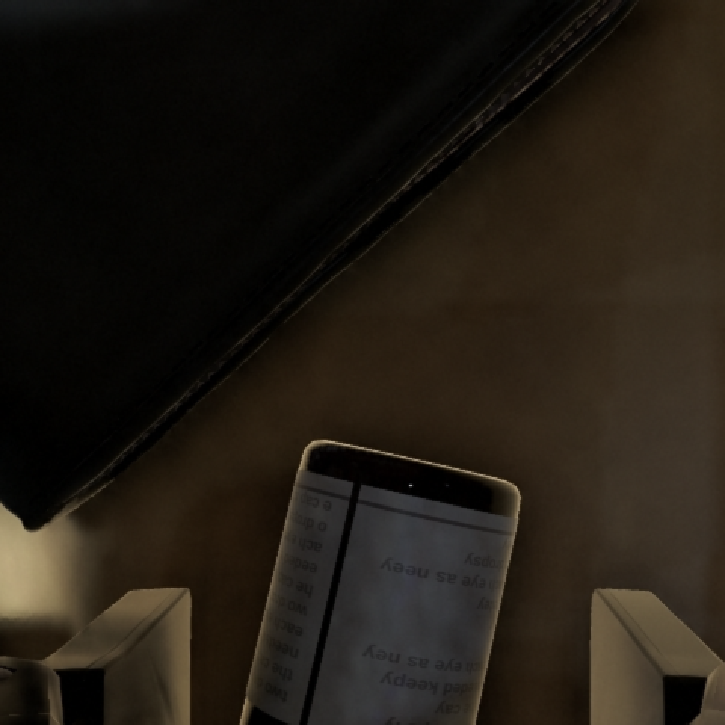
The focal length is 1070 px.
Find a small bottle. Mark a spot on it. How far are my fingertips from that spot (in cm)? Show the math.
Where the fingertips would meet: at (388, 668), depth ≈ 12.7 cm
Small bottle: at (401, 627), depth ≈ 11.1 cm
Ahead = object depth - fingertip depth = 11.1 - 12.7 = -1.6 cm
Right of the fingertips ≈ 0.1 cm
Down from the fingertips ≈ -0.9 cm
Straight-line distance = √(ahead² + right² + down²) = √((-1.6)² + 0.1² + (-0.9)²) = 1.8 cm
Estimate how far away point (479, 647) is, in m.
0.12
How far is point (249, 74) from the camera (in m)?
0.12
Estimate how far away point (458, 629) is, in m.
0.11
